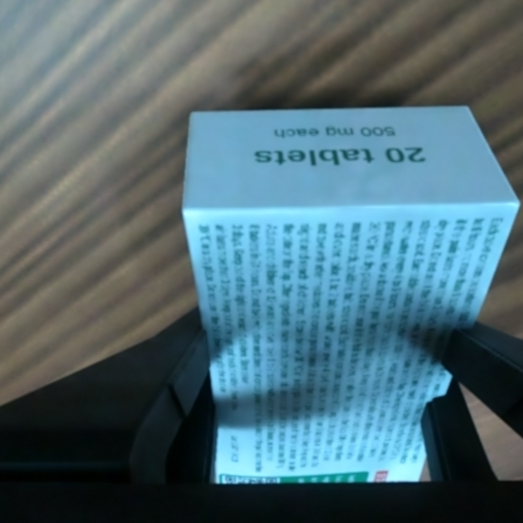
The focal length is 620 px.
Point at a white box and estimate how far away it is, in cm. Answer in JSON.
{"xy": [347, 373], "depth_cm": 11.6}
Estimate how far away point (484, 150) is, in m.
0.100
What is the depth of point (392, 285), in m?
0.101
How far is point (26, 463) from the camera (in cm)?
6.0
